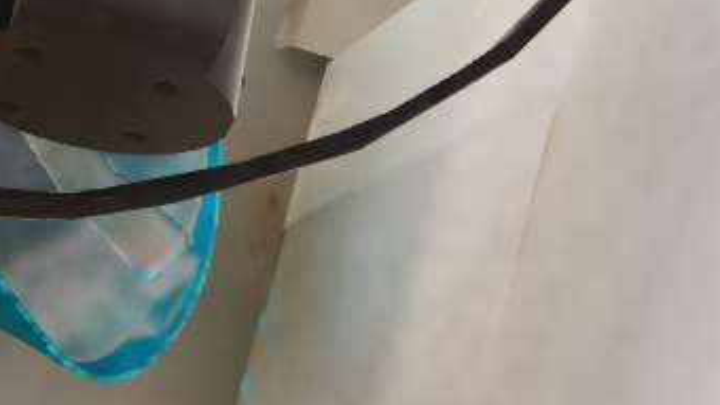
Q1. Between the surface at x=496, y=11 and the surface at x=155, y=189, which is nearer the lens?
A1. The closer one is the surface at x=155, y=189.

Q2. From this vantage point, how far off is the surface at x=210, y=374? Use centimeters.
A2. Approximately 75 centimeters.

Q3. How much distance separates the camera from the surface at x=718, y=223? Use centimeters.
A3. Approximately 37 centimeters.

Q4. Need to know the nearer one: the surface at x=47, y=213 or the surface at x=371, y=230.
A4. The surface at x=47, y=213.

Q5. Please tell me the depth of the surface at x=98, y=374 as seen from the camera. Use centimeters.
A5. Looks like 52 centimeters.

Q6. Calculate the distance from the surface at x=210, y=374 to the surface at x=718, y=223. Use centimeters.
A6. It's about 41 centimeters.

